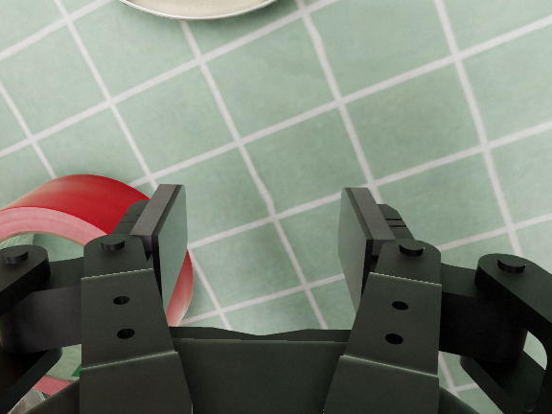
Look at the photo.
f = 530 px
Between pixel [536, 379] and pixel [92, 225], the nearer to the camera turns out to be pixel [536, 379].
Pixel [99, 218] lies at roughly 8.6 inches from the camera.
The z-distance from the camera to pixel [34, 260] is 4.1 inches.
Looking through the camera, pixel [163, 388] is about 2.4 inches away.
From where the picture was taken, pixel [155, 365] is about 2.5 inches away.
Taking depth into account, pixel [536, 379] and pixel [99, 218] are 6.7 inches apart.
